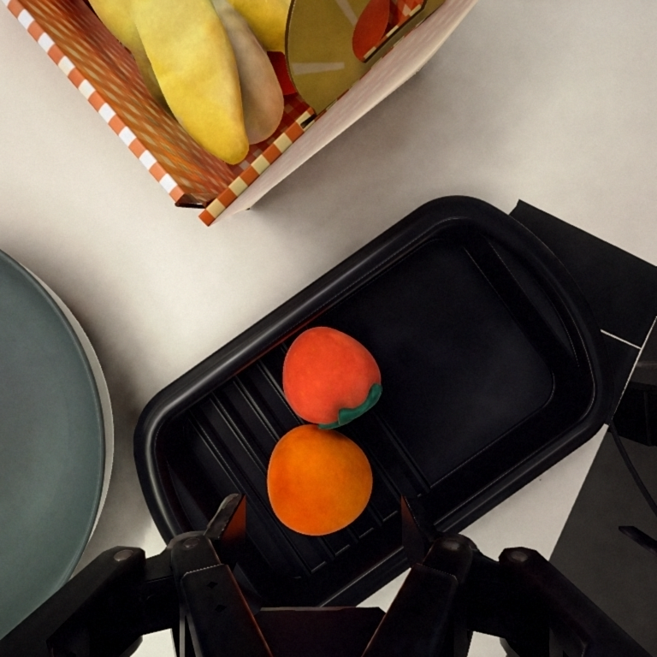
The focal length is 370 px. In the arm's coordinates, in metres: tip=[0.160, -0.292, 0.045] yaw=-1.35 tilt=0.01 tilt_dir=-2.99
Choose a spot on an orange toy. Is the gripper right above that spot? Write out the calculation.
Orange toy: at (303, 463)
Spot straight below the gripper: (323, 501)
Gap right in the image ≈ -0.009 m
Gap up in the image ≈ 0.017 m
Image right, in the arm's axes = (cos(yaw), sin(yaw)) = (cos(-1.35), sin(-1.35)) = (0.219, -0.976)
Image up, in the arm's axes = (-sin(yaw), cos(yaw)) = (0.976, 0.219)
Move = gap right · image right + gap up · image up = -0.009 · (0.219, -0.976) + 0.017 · (0.976, 0.219) = (0.015, 0.013) m
Goal = tip + move = (0.160, -0.292) + (0.015, 0.013) = (0.175, -0.279) m
Length of the move = √(0.015² + 0.013²) = 0.01985 m
Lined up (within 0.02 m)? 0.01985 < 0.02, so yes
